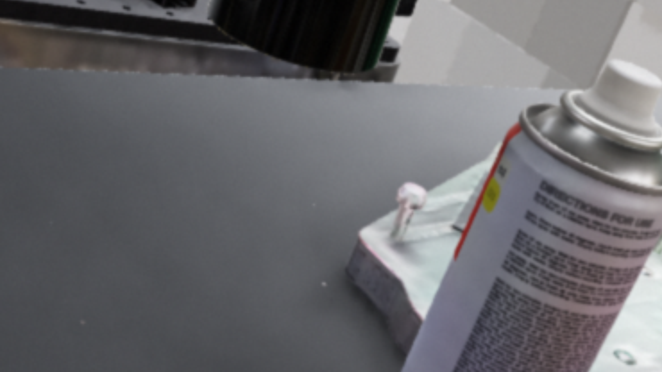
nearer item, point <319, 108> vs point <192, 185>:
Point <192, 185>.
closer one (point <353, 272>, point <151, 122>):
Point <353, 272>.
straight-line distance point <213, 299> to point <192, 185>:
9.6 centimeters.
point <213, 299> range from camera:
44.1 centimeters.
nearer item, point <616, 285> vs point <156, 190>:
Point <616, 285>.
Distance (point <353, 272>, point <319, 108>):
20.1 centimeters.
